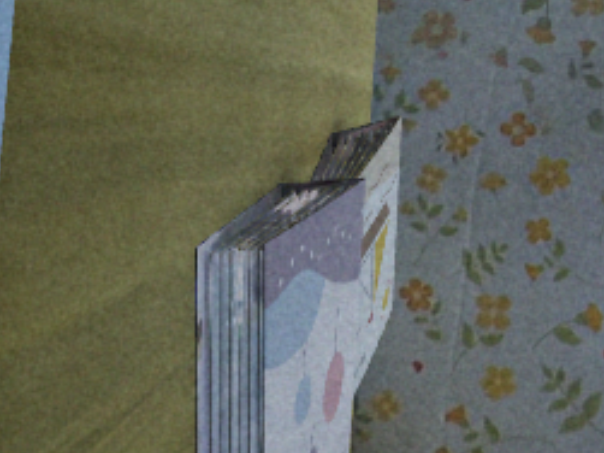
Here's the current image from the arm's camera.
Between the white photo album at pixel (289, 271) and the point at (1, 104), the object deeper in the scene is the white photo album at pixel (289, 271).
Measured from the camera, the point at (265, 326) is 13 inches away.
The camera is separated from the point at (376, 280) by 23 inches.
The point at (222, 374) lies at roughly 13 inches from the camera.
